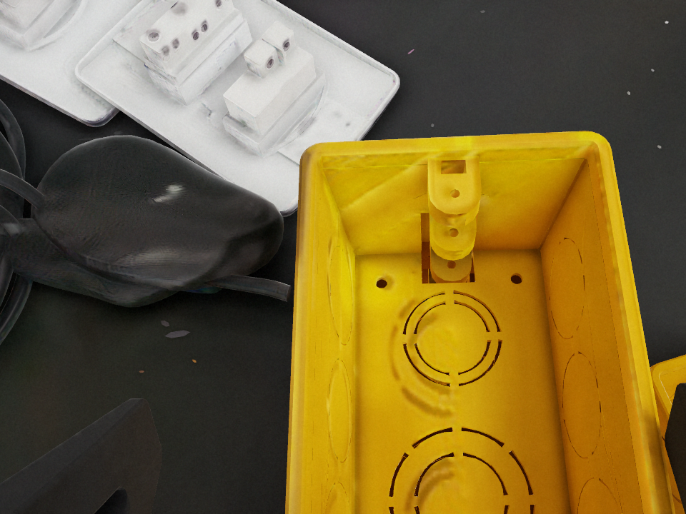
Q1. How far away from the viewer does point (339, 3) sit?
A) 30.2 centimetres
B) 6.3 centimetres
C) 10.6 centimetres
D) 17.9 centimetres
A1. A

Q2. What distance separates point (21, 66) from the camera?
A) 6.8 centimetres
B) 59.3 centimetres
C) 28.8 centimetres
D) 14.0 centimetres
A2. C

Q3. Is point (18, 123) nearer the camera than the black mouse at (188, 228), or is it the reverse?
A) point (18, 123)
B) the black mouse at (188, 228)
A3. B

